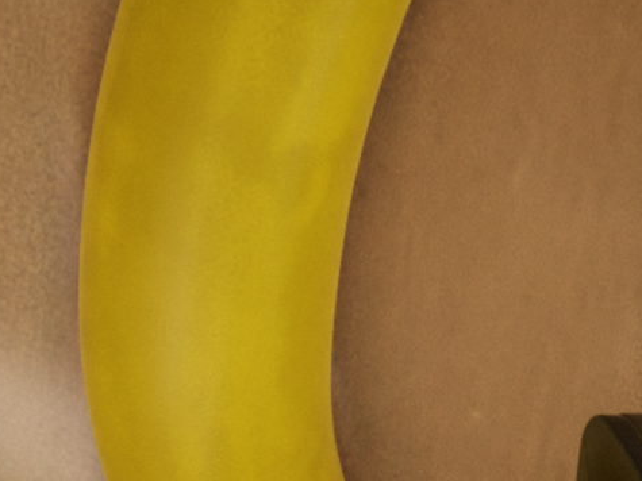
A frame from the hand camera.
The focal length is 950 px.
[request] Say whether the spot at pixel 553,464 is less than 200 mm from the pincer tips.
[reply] Yes.
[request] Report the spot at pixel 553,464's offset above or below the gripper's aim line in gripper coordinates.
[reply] Down 45 mm.
